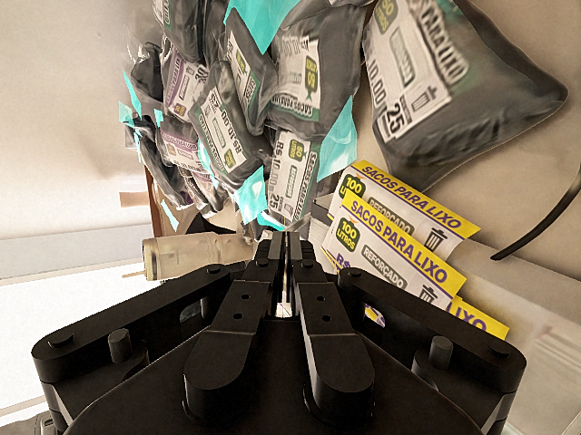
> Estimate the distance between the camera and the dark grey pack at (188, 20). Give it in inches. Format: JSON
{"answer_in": 20.1}
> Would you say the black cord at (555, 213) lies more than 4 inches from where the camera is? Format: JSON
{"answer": true}
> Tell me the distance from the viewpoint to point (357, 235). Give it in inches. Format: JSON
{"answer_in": 12.1}
